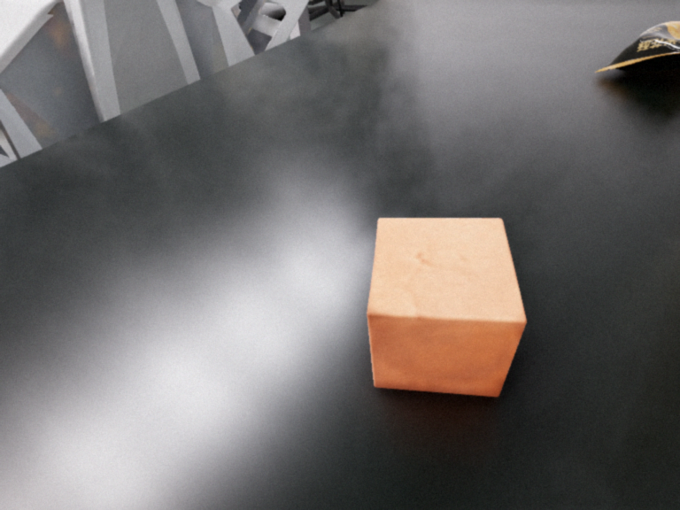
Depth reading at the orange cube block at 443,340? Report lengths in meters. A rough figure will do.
0.09
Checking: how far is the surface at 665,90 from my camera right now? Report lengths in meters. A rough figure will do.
0.22
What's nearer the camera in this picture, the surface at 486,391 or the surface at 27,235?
surface at 486,391
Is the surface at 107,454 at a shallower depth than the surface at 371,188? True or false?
True.
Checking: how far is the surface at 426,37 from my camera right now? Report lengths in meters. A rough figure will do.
0.33
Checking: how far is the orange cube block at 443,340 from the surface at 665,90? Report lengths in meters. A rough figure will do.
0.23
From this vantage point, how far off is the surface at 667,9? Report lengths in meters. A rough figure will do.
0.31
